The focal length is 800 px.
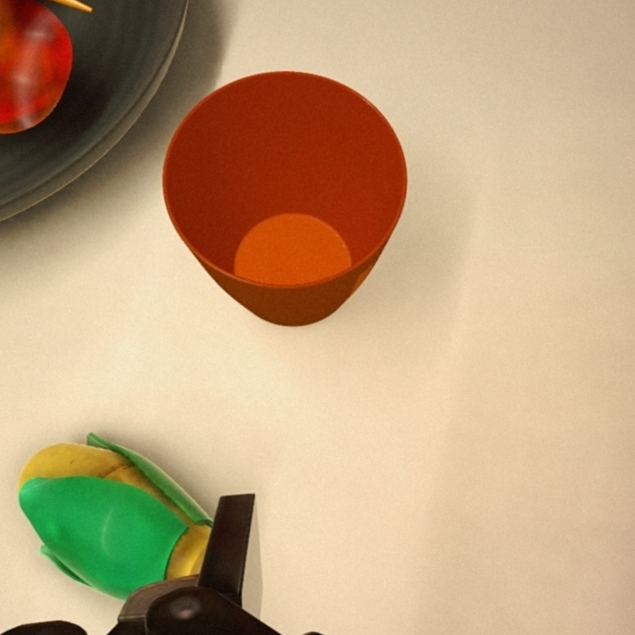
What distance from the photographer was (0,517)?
0.30 meters

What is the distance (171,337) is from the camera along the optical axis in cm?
32.0

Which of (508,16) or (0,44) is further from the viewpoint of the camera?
(508,16)

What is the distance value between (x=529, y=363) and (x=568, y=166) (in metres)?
0.09

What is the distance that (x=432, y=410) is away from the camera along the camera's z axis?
12.21 inches

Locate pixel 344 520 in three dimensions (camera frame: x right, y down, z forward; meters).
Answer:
(0.010, 0.075, 0.297)

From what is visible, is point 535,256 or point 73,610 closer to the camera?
point 73,610

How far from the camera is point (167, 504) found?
27.0 centimetres

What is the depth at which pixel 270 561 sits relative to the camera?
29.2 cm

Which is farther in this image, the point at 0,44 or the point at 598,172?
the point at 598,172

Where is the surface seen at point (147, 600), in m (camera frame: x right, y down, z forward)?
(-0.026, 0.044, 0.124)

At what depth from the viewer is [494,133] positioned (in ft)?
1.15

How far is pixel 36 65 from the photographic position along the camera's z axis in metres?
0.32

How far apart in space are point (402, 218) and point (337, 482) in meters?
0.11

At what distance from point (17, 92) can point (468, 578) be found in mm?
255

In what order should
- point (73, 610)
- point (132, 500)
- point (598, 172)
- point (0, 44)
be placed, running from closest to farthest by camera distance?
point (132, 500), point (73, 610), point (0, 44), point (598, 172)

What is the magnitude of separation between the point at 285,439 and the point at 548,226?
14.2cm

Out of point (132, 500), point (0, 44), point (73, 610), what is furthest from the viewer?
point (0, 44)

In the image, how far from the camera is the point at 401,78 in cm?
35.9

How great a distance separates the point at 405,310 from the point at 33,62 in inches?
7.01

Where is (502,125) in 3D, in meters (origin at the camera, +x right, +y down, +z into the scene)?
(0.082, -0.085, 0.351)

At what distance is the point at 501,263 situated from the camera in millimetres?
330

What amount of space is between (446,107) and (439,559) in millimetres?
193
